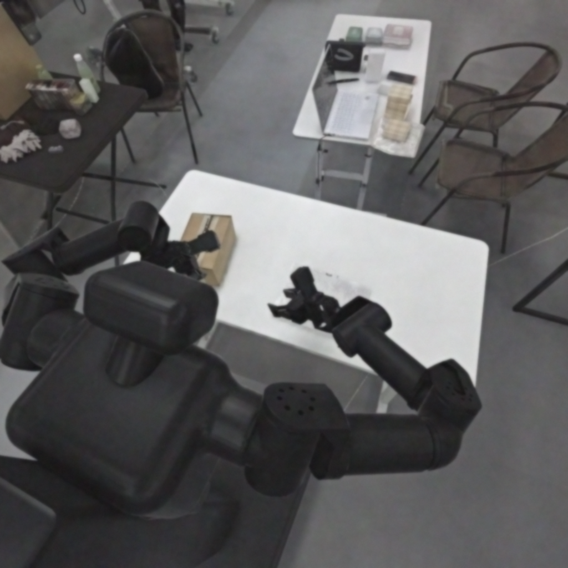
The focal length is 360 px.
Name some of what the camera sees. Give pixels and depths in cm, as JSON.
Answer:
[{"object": "tall white box", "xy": [380, 55], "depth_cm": 183.0}, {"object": "chair", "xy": [500, 172], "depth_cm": 167.0}, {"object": "snack container", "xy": [42, 94], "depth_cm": 178.2}, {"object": "laptop", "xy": [352, 121], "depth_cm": 178.1}]

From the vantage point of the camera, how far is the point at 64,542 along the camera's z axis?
0.35 m

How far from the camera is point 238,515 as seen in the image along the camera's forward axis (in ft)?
4.50

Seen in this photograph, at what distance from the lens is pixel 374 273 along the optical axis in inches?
48.53

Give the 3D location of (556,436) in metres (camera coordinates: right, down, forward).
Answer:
(1.260, 0.706, 1.675)

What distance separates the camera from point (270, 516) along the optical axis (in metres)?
1.37

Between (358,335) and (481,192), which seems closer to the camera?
(358,335)

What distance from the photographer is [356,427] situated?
50.7 cm

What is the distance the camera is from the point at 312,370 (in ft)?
6.15

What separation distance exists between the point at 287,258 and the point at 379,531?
4.009 ft

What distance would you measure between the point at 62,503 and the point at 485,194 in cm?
209.6

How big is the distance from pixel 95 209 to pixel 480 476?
8.889 ft

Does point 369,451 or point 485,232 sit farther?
point 485,232

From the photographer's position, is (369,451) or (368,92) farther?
(368,92)

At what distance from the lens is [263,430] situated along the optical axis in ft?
1.50

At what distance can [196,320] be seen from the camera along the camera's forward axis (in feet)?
1.46

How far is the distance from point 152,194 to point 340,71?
4.775ft

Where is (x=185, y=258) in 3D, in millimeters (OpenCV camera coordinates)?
(-260, -67, 956)
